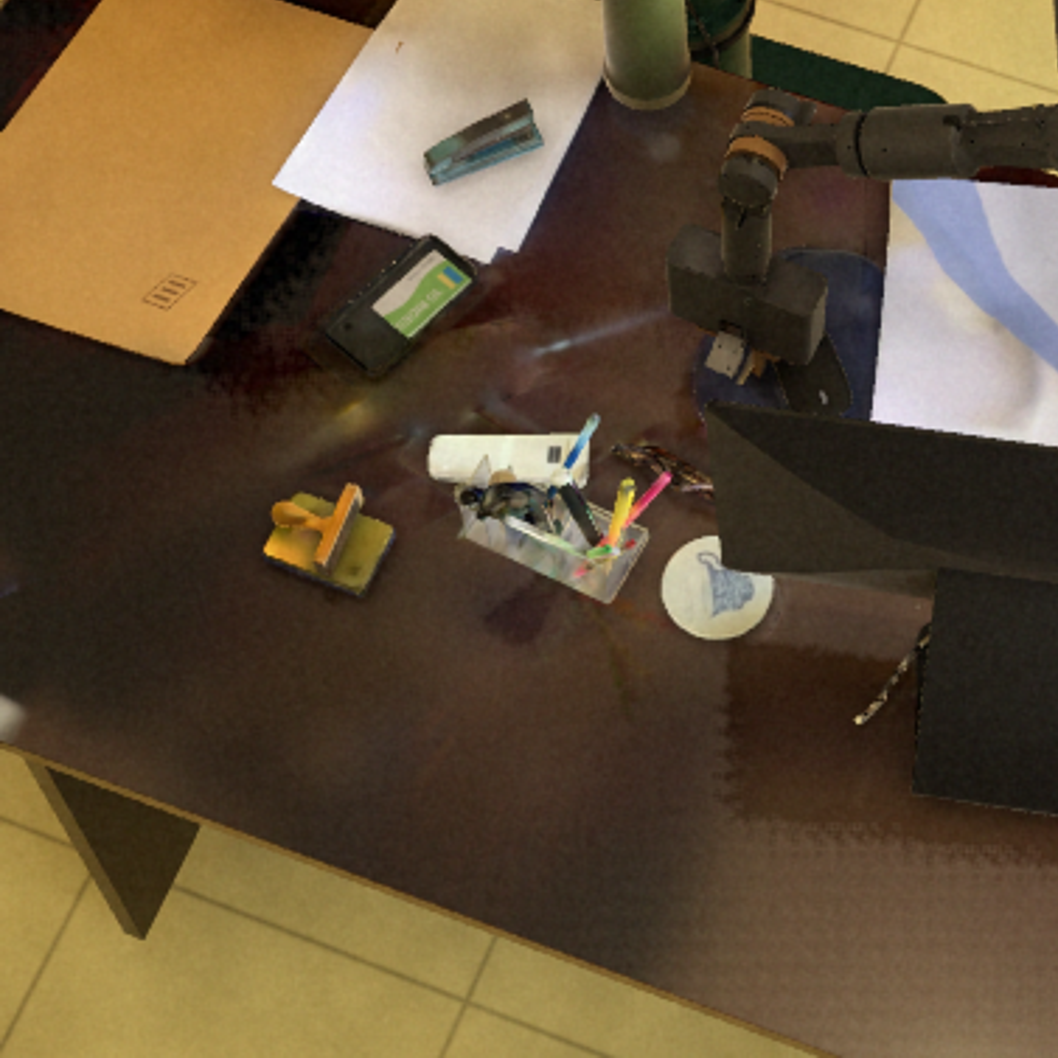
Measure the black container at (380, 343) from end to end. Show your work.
Real span ~ 14.7 cm
Edges: (346, 356), (459, 252)
Span in pixels = sqrt((459 - 346)**2 + (356 - 252)**2) = 154 px
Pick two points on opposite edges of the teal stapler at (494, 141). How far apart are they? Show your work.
Real span ~ 11.0 cm
Edges: (429, 174), (532, 123)
Span in pixels = sqrt((532 - 429)**2 + (174 - 123)**2) = 115 px
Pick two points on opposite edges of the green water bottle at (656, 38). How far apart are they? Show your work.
Real span ~ 7.9 cm
Edges: (604, 44), (687, 36)
Span in pixels = sqrt((687 - 604)**2 + (44 - 36)**2) = 83 px
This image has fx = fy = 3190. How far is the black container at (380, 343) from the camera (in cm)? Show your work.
Depth = focal length * real span / span in pixels = 3190 * 14.7 / 154 = 304.5 cm
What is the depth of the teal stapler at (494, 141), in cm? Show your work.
Depth = focal length * real span / span in pixels = 3190 * 11.0 / 115 = 305.1 cm
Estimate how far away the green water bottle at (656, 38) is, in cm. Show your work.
Depth = focal length * real span / span in pixels = 3190 * 7.9 / 83 = 303.6 cm
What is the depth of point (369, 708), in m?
2.807
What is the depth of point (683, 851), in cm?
273.6
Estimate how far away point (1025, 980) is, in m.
2.674
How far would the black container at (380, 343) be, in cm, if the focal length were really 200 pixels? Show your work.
Depth = focal length * real span / span in pixels = 200 * 14.7 / 154 = 19.1 cm
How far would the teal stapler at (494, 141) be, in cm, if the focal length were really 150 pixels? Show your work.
Depth = focal length * real span / span in pixels = 150 * 11.0 / 115 = 14.3 cm
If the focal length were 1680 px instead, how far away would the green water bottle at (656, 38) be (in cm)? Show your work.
Depth = focal length * real span / span in pixels = 1680 * 7.9 / 83 = 159.9 cm
